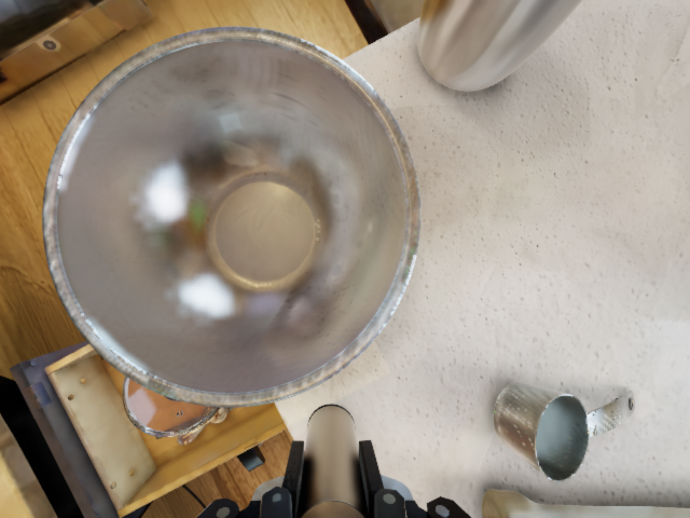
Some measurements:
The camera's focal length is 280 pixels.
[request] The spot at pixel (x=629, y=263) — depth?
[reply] Close to 9.1 in.
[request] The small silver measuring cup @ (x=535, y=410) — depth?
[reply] Close to 7.3 in.
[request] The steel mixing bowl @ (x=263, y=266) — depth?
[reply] Close to 8.6 in.
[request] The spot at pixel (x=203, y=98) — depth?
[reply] Close to 6.9 in.
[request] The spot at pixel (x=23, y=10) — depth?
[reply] Close to 32.3 in.
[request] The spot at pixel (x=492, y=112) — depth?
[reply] Close to 9.0 in.
